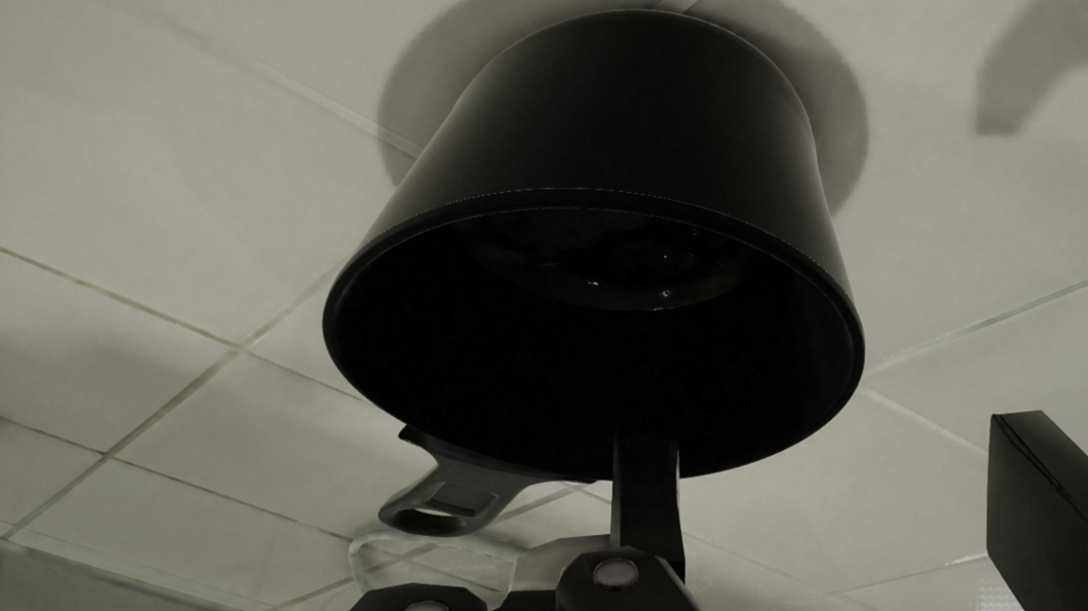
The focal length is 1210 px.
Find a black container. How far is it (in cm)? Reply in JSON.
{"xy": [656, 258], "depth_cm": 24.0}
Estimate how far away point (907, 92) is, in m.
0.205
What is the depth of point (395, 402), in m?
0.229
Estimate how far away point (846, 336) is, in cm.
19.2
